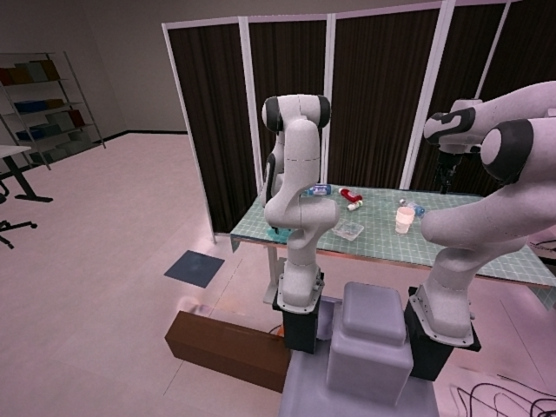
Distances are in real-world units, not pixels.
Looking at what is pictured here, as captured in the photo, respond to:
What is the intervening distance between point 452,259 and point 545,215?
349 millimetres

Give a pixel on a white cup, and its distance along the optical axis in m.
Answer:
(401, 227), 1.247 m

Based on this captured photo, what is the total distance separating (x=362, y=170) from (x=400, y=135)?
1.205ft

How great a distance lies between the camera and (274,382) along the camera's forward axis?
4.253 ft

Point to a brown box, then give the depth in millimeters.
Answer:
(221, 348), 1348 millimeters

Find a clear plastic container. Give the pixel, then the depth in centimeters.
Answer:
[352, 228], 130.6 centimeters

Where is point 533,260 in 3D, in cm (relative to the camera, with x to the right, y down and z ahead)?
(111.3, 22.5, 108.1)

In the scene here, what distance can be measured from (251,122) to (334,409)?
1645mm

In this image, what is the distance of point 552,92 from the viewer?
0.456 meters

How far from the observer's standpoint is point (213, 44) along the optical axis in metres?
1.535

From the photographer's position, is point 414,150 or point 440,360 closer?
point 440,360

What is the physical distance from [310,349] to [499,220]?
3.092ft

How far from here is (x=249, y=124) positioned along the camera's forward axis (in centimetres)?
175.5

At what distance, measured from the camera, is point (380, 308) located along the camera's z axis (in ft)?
2.905

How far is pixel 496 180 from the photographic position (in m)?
0.504

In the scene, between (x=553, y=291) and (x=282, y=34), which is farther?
(x=282, y=34)

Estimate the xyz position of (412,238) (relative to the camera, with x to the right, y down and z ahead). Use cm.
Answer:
(67.2, 15.0, 124.5)

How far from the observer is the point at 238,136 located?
1.820 meters

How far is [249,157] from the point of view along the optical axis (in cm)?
189.0

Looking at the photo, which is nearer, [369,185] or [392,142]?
[392,142]
